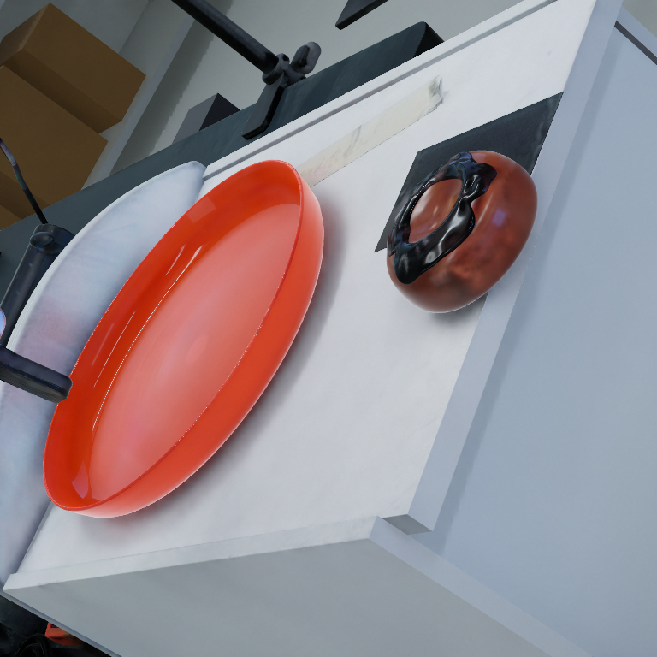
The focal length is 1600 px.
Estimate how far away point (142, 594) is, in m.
0.668
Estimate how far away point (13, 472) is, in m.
0.763
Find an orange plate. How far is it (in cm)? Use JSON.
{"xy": [135, 421], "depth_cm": 73.1}
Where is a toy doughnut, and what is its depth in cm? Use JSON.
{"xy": [460, 264], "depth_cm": 53.9}
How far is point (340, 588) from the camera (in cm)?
57.2
